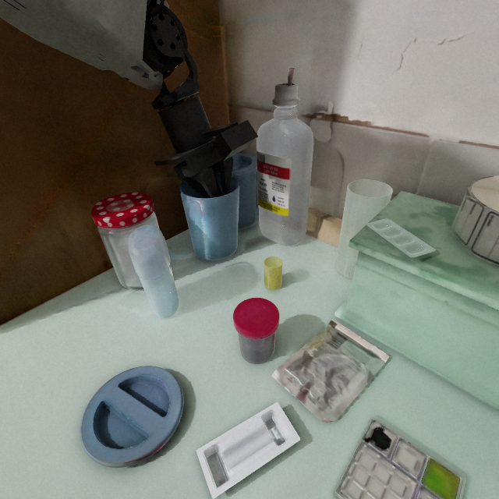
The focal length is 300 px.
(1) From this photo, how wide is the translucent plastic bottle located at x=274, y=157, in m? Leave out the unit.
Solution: 0.082
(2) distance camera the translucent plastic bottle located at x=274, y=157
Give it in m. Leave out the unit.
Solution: 0.417
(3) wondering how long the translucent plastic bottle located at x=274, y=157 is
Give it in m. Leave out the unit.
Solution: 0.232
